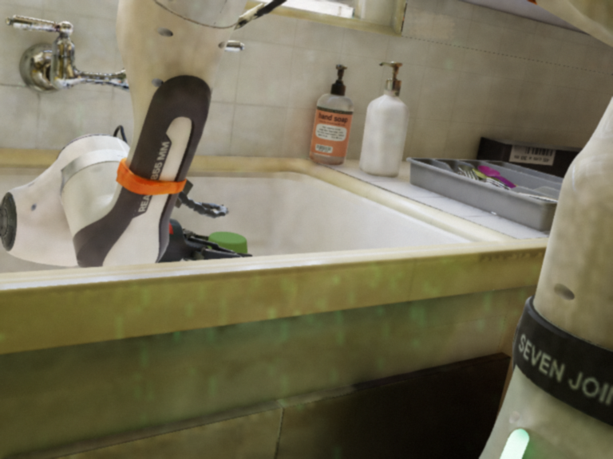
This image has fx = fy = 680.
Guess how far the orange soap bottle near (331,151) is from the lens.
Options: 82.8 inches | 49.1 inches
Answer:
49.1 inches
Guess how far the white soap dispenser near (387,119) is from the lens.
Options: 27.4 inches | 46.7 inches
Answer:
46.7 inches
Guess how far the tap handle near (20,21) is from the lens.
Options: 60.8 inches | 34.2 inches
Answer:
34.2 inches
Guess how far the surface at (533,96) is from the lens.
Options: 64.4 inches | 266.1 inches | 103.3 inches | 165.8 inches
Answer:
64.4 inches
